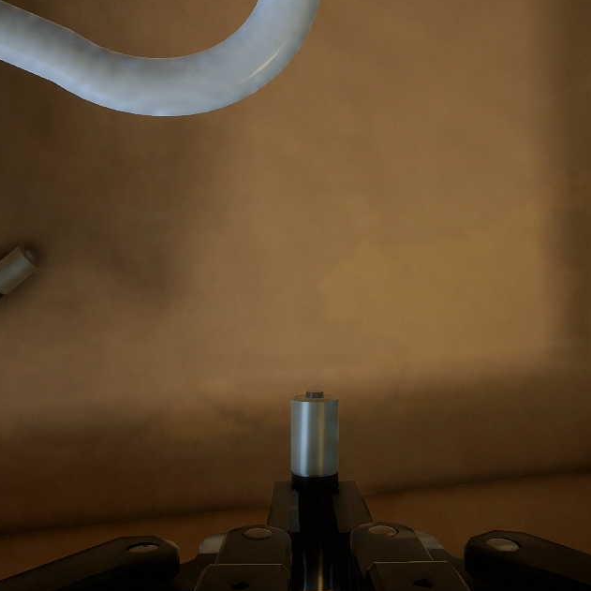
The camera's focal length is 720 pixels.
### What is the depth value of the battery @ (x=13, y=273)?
26.1 cm

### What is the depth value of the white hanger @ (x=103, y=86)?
9.8 cm

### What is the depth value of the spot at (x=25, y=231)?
26.9 cm

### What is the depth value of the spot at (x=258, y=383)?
27.9 cm

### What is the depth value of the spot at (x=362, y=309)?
27.4 cm

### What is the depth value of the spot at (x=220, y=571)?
9.5 cm

